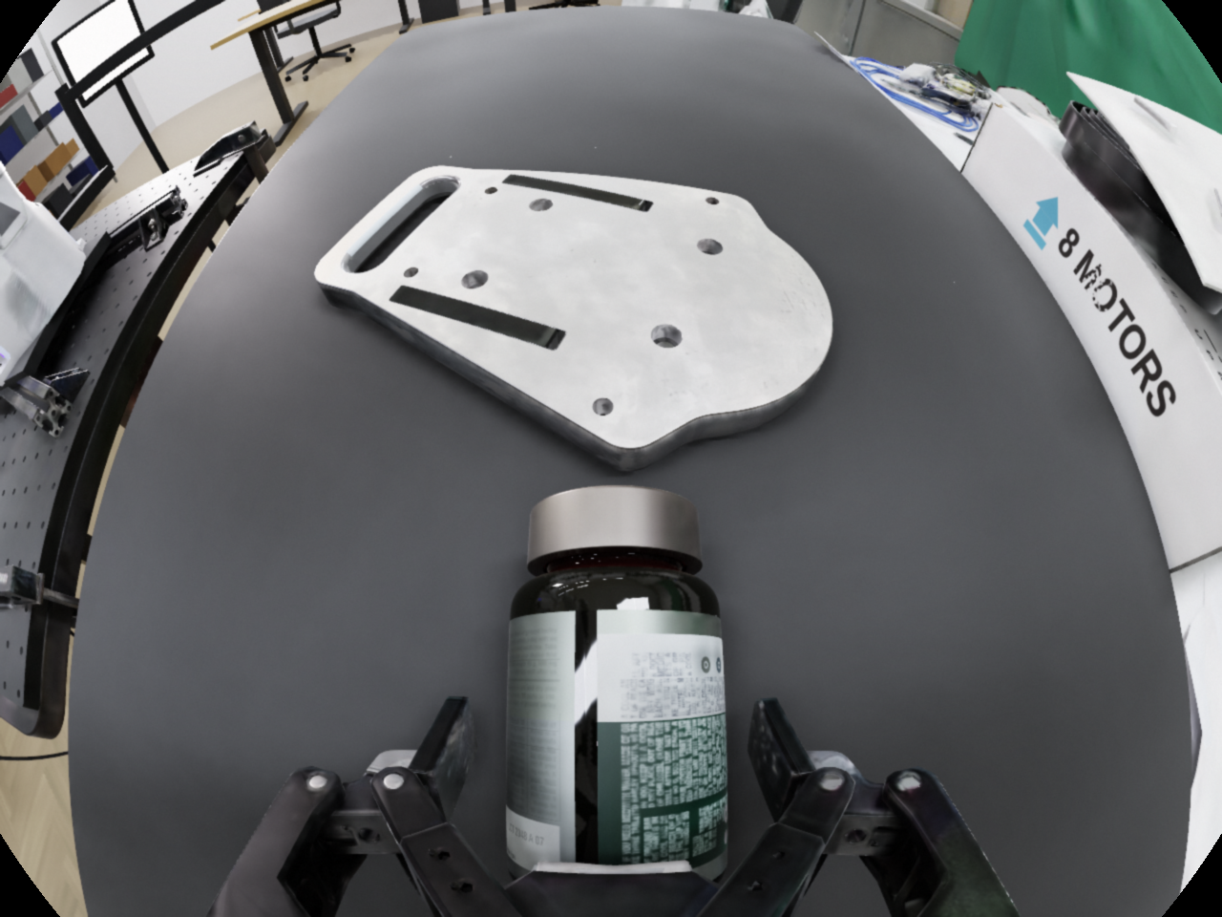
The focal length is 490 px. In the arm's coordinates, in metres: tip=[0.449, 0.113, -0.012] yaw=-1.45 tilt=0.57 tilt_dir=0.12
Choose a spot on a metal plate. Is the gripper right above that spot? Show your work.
Metal plate: at (634, 372)
Going straight down, the gripper lands at: (611, 705)
Error right in the picture ≈ 0.008 m
Error up in the picture ≈ 0.128 m
Picture right, in the arm's axes = (cos(yaw), sin(yaw)) = (cos(-1.45), sin(-1.45)) = (0.121, -0.993)
Picture up, in the arm's axes = (-sin(yaw), cos(yaw)) = (0.993, 0.121)
Move = error right * picture right + error up * picture up = 0.008 * (0.121, -0.993) + 0.128 * (0.993, 0.121) = (0.128, 0.008) m
New position = tip + move = (0.449, 0.113) + (0.128, 0.008) = (0.577, 0.121) m
Distance to move = sqrt(0.128^2 + 0.008^2) = 0.128 m
Lined up (within 0.02 m)? 0.128 >= 0.02, so no
